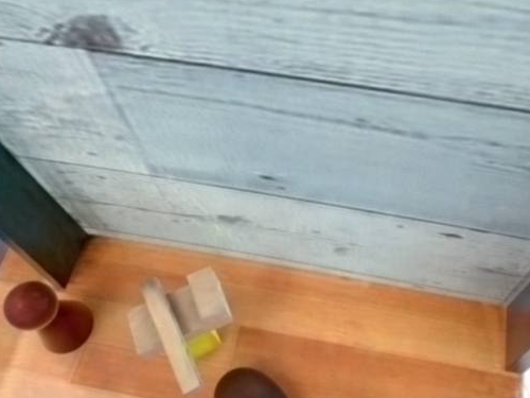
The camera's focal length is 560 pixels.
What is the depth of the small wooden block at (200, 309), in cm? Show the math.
True span ≈ 3.8 cm
Opposite edges: (186, 275), (210, 331)
Span in pixels = √((210 − 186)² + (331 − 275)²) = 61 px
Distance = focal length × true span / span in pixels = 560 × 3.8 / 61 = 34.9 cm
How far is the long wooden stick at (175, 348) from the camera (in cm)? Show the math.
True span ≈ 7.2 cm
Opposite edges: (146, 280), (194, 393)
Span in pixels = √((194 − 146)² + (393 − 280)²) = 123 px
Distance = focal length × true span / span in pixels = 560 × 7.2 / 123 = 32.8 cm
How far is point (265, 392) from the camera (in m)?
0.35
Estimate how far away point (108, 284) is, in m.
0.42
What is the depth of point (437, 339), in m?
0.40
